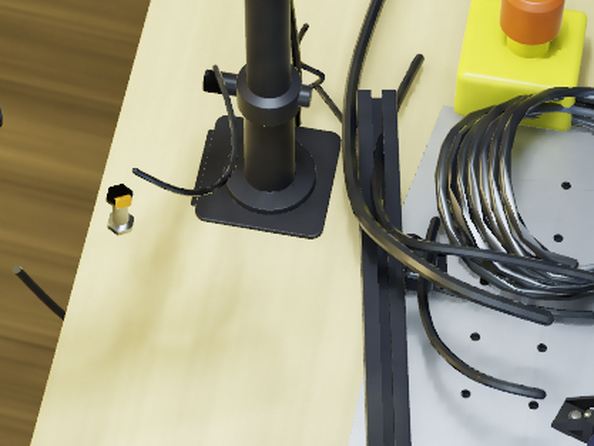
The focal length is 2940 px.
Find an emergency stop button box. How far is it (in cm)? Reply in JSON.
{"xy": [516, 53], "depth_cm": 183.9}
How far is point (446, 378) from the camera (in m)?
1.74
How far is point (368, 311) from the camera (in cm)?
174.2
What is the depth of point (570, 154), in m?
1.84
